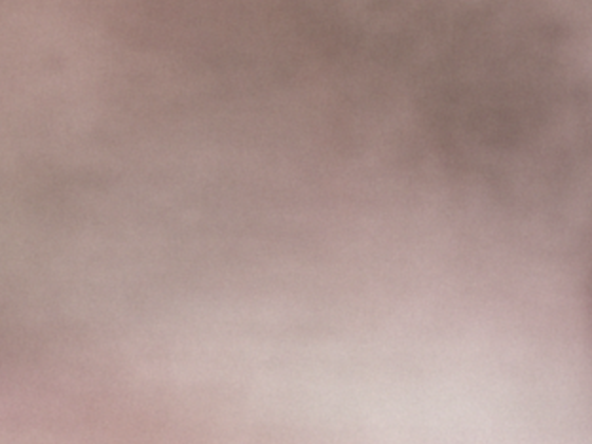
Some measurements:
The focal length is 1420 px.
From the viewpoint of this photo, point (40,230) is 0.155m away.
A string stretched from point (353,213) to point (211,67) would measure 0.022m.
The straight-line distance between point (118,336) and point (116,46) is 0.033m.
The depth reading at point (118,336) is 0.158m.
